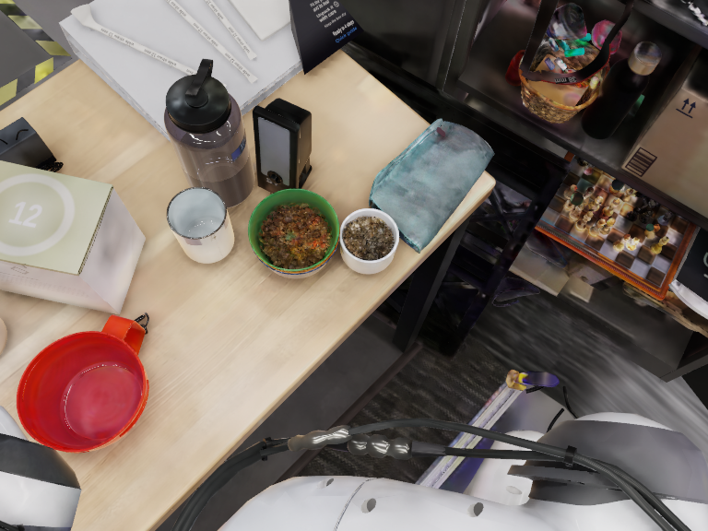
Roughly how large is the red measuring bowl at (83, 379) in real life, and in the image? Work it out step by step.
Physical size ≈ 14.1 cm
Edges: (64, 336), (113, 443)
Apparent size = √((113 − 64)² + (443 − 336)²) = 118 px
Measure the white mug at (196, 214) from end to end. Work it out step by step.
Physical size ≈ 10.7 cm
Edges: (183, 189), (221, 259)
Apparent size = √((221 − 183)² + (259 − 189)²) = 80 px
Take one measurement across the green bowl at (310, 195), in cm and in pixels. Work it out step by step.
Physical size ≈ 11.9 cm
Edges: (248, 229), (339, 229)
Apparent size = 339 − 248 = 91 px
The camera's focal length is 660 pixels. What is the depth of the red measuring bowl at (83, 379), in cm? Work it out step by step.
Depth = focal length × physical size ÷ apparent size = 660 × 14.1 ÷ 118 = 78.9 cm
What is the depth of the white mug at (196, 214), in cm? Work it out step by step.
Depth = focal length × physical size ÷ apparent size = 660 × 10.7 ÷ 80 = 88.3 cm
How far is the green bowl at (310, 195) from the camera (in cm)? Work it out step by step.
Depth = focal length × physical size ÷ apparent size = 660 × 11.9 ÷ 91 = 86.3 cm
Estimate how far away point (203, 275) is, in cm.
90.4
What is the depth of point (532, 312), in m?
2.02
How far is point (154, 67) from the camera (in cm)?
96.0
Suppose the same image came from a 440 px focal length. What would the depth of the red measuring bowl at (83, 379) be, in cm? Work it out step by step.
Depth = focal length × physical size ÷ apparent size = 440 × 14.1 ÷ 118 = 52.6 cm
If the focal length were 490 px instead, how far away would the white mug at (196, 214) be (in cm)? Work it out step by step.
Depth = focal length × physical size ÷ apparent size = 490 × 10.7 ÷ 80 = 65.5 cm
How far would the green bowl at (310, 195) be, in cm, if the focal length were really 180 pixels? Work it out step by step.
Depth = focal length × physical size ÷ apparent size = 180 × 11.9 ÷ 91 = 23.5 cm
